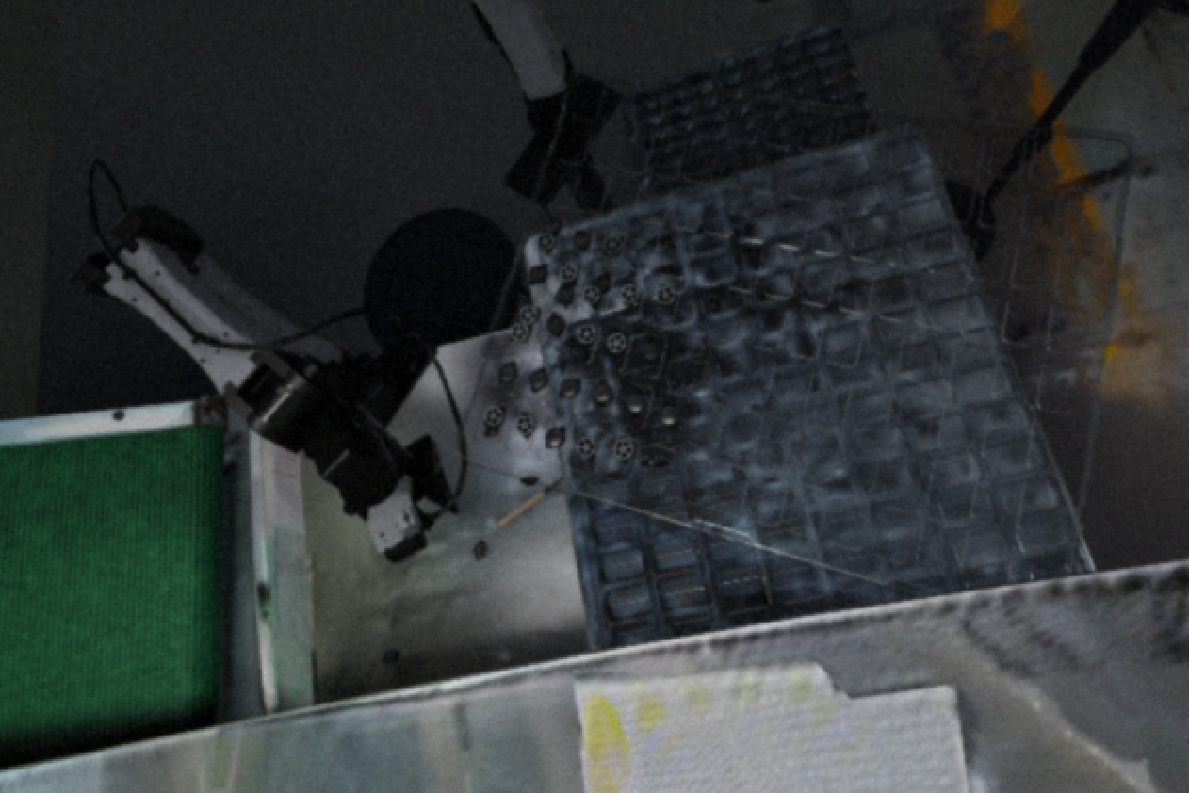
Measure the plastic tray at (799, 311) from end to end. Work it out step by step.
Physical size ≈ 52.4 cm
Edge pixels: (501, 289), (1101, 376)
Size in pixels = √((1101 - 501)² + (376 - 289)²) = 606 px
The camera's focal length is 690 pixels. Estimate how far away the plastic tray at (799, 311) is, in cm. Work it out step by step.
Distance = focal length · physical size / size in pixels = 690 · 52.4 / 606 = 59.7 cm
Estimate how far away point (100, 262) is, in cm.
73.5
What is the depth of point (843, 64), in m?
1.284
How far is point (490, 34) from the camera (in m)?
0.798
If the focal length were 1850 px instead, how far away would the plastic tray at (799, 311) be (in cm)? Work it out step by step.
Distance = focal length · physical size / size in pixels = 1850 · 52.4 / 606 = 160.0 cm
